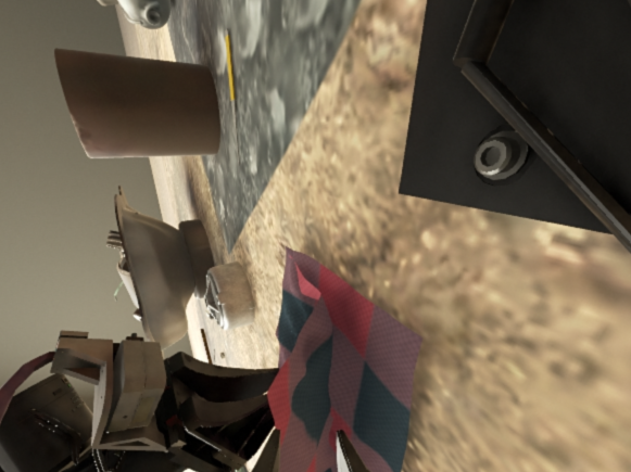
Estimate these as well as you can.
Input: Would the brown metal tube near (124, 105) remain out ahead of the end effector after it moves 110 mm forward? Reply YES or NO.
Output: YES.
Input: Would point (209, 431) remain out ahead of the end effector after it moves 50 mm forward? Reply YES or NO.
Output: YES.
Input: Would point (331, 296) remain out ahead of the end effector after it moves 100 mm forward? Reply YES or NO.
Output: NO.
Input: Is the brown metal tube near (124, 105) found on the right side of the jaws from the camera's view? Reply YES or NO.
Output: NO.
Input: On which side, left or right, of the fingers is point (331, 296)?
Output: Right.
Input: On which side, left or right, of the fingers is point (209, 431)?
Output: Left.
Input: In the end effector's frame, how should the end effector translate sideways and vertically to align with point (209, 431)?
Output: Left: 74 mm and down: 36 mm.
